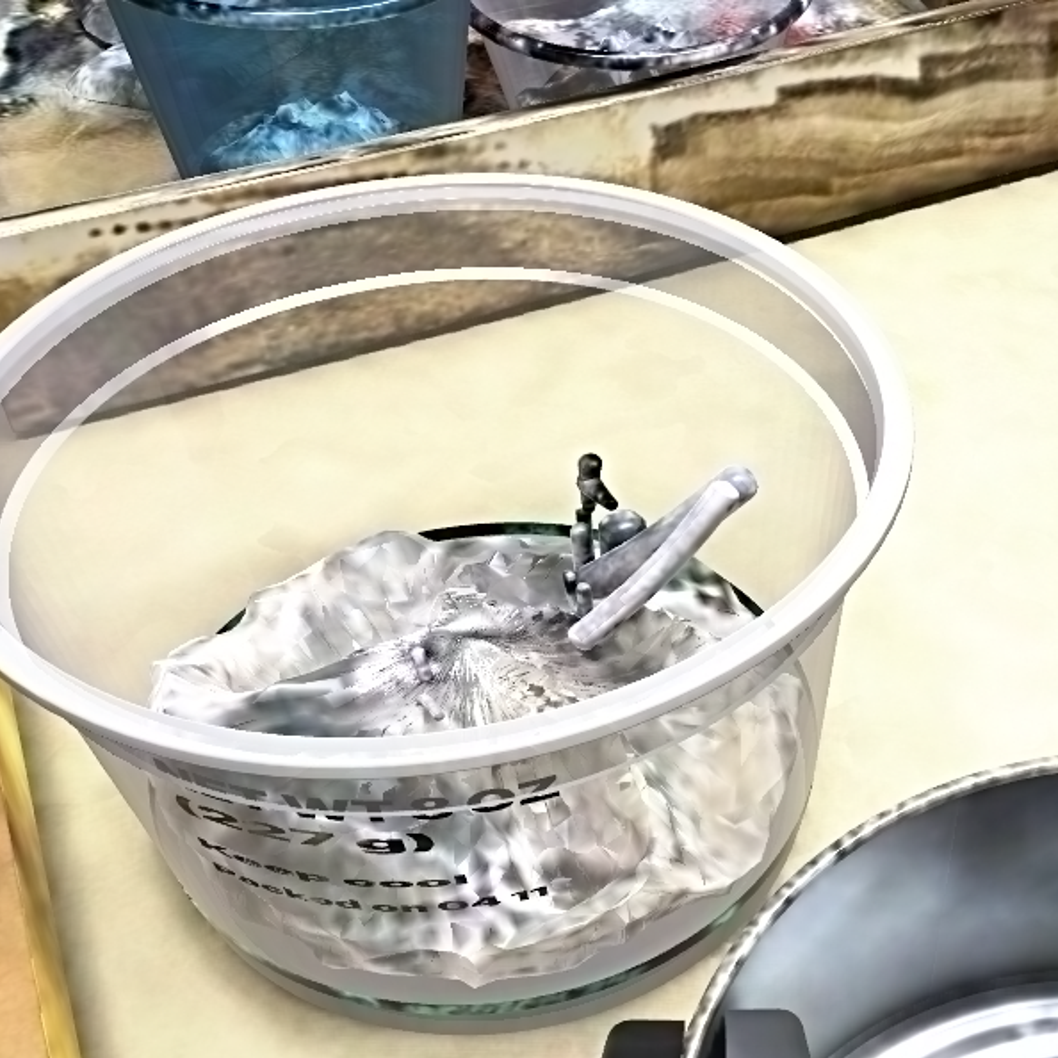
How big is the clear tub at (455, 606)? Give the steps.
Actual size ≈ 12.0 cm
Opposite edges: (193, 224), (772, 884)
Size in pixels = √((772 - 193)² + (884 - 224)²) = 878 px
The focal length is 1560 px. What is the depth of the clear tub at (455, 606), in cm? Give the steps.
Depth = focal length × actual size / size in pixels = 1560 × 12.0 / 878 = 21.3 cm
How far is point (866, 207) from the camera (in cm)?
34.6
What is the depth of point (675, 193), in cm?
32.0
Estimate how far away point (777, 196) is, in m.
0.332
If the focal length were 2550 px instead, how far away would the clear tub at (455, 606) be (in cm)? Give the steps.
Depth = focal length × actual size / size in pixels = 2550 × 12.0 / 878 = 34.9 cm
